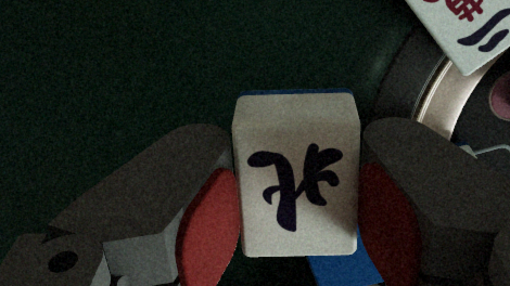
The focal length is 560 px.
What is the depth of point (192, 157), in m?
0.146
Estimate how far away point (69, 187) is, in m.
0.258
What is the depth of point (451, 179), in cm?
13.4
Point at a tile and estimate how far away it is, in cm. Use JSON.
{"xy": [294, 191], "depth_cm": 15.4}
